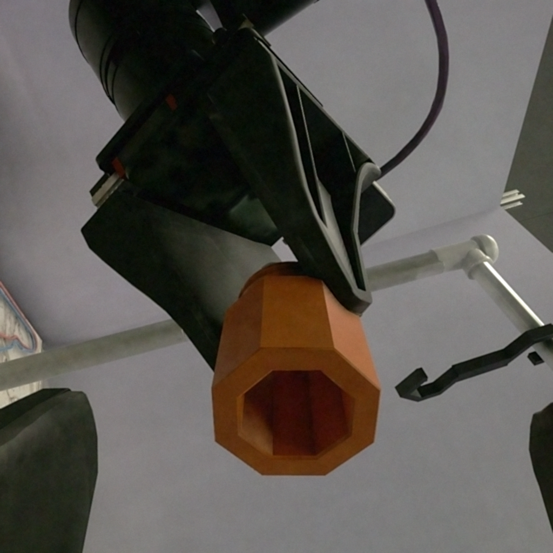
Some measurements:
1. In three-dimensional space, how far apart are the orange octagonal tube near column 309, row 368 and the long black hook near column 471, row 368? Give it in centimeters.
Approximately 32.3 centimetres.
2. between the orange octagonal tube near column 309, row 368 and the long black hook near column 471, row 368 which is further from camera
The long black hook.
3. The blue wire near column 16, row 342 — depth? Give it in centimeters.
Approximately 67.4 centimetres.
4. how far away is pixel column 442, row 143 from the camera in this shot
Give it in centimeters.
Approximately 85.4 centimetres.
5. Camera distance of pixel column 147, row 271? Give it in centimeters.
Approximately 14.2 centimetres.
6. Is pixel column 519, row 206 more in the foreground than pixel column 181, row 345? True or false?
False.
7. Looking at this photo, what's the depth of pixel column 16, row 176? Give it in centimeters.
Approximately 64.9 centimetres.
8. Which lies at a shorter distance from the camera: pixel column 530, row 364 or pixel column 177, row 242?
Pixel column 177, row 242.
